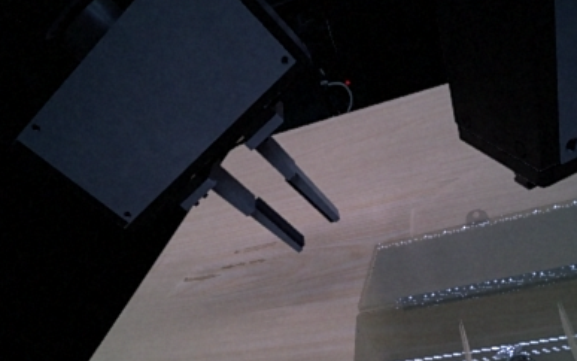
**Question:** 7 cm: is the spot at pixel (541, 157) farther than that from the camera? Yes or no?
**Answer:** Yes

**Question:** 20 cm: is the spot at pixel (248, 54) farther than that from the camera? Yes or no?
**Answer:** Yes

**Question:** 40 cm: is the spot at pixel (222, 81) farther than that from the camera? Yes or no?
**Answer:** No

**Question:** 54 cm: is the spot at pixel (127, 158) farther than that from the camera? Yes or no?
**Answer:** No

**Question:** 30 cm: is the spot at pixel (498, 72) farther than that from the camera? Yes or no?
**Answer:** No

